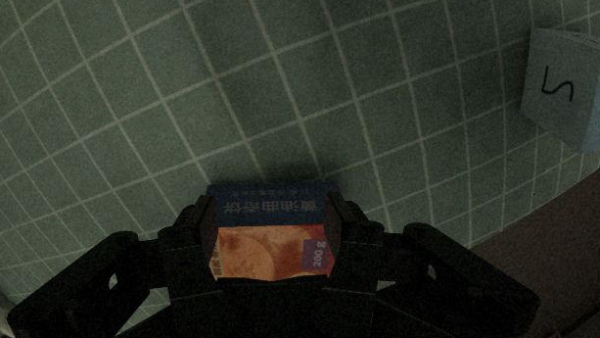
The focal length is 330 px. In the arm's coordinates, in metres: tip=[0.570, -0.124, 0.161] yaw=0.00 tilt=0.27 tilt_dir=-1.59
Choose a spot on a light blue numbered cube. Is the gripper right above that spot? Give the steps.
Light blue numbered cube: pixel (567, 72)
Spot straight below the gripper: (269, 144)
Error right in the picture ≈ 0.192 m
Error up in the picture ≈ 0.069 m
Picture right, in the arm's axes = (cos(yaw), sin(yaw)) = (cos(0.00), sin(0.00)) = (1.000, 0.000)
Picture up, in the arm's axes = (-sin(yaw), cos(yaw)) = (0.000, 1.000)
Move = error right · picture right + error up · picture up = 0.192 · (1.000, 0.000) + 0.069 · (0.000, 1.000) = (0.192, 0.069) m
Goal = tip + move = (0.570, -0.124) + (0.192, 0.069) = (0.762, -0.055) m
Distance to move = √(0.192² + 0.069²) = 0.204 m
Lined up (within 0.02 m)? 0.204 ≥ 0.02, so no
